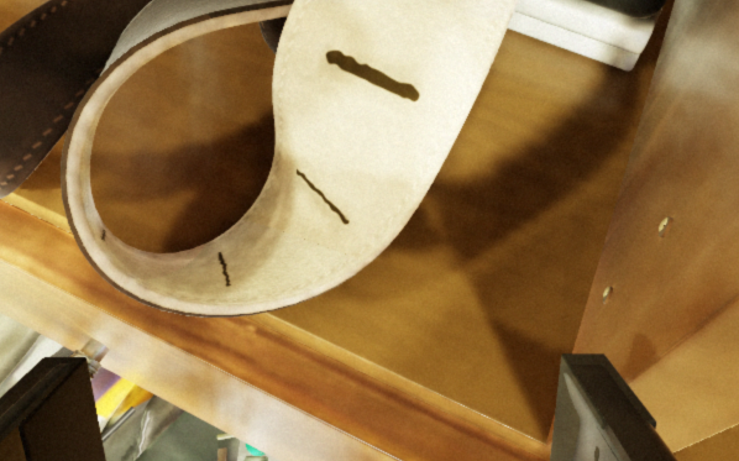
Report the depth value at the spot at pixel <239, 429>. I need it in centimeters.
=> about 24.5 centimetres
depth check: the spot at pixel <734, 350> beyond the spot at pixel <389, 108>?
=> no
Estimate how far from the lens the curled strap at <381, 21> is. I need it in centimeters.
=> about 13.4 centimetres
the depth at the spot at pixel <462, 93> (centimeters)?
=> about 13.1 centimetres
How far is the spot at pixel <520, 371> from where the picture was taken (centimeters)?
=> about 15.6 centimetres
